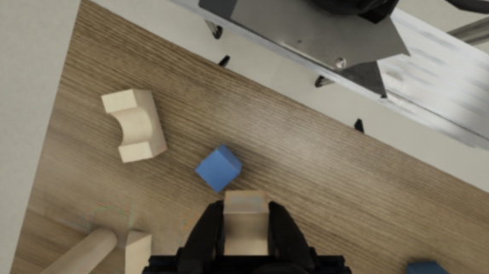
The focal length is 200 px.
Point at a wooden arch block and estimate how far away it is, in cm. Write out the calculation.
Location: (147, 138)
Opposite edges: (125, 90), (145, 158)
Size in the image = sqrt((145 - 125)^2 + (158 - 90)^2) = 71 px
Actual size ≈ 6.0 cm
Depth = focal length * actual size / size in the image = 200 * 6.0 / 71 = 16.9 cm
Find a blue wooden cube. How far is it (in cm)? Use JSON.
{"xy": [213, 167], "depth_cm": 17.4}
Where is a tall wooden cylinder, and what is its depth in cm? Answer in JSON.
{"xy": [75, 260], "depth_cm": 18.0}
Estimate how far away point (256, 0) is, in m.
0.164
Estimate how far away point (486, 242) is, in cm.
20.5
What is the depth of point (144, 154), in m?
0.173
